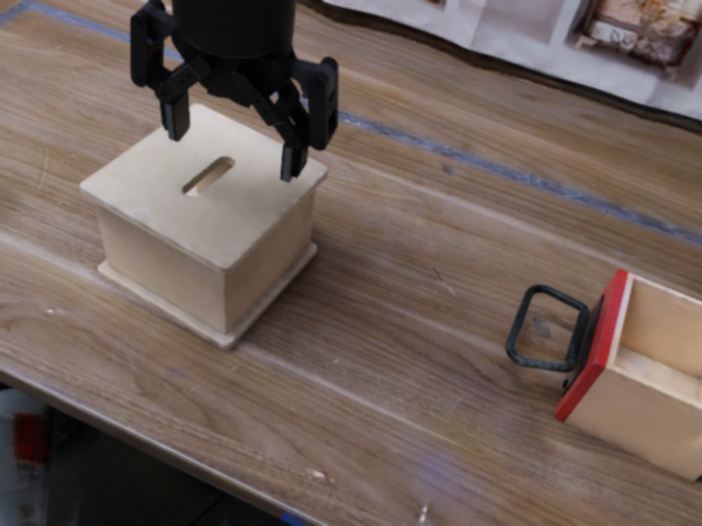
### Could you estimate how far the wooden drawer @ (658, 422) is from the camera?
525mm

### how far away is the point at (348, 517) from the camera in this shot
497mm

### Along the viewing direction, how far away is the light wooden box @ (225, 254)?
506mm

